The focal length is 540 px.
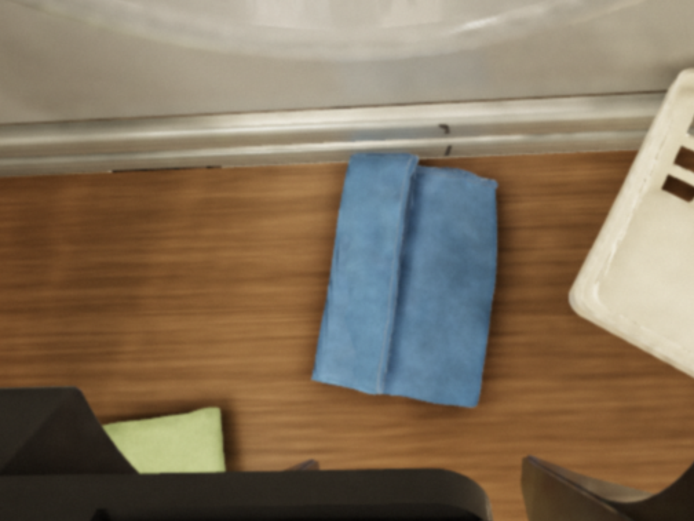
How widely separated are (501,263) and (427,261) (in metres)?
0.04

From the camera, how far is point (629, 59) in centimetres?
17.7

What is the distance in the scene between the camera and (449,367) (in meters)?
0.22

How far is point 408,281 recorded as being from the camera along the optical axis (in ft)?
0.75

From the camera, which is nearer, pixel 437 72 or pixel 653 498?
pixel 653 498

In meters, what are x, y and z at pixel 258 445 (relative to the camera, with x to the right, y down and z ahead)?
(-0.036, 0.077, 0.240)

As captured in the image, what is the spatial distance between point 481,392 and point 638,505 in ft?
0.51

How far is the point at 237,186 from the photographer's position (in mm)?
260

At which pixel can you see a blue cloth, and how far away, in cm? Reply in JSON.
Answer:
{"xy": [435, 230], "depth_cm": 23.1}

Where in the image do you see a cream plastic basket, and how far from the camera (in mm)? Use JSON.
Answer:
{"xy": [676, 312], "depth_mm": 221}

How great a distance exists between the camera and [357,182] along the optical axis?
0.772 feet

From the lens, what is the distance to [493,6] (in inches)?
6.38

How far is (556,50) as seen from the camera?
0.563ft

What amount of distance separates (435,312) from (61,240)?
179mm

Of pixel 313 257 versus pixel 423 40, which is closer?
pixel 423 40

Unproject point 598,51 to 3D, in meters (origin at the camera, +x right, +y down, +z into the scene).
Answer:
(0.087, -0.072, 0.172)

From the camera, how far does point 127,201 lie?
0.27 m

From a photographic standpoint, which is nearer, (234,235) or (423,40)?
(423,40)

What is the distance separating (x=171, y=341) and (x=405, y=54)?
162 millimetres
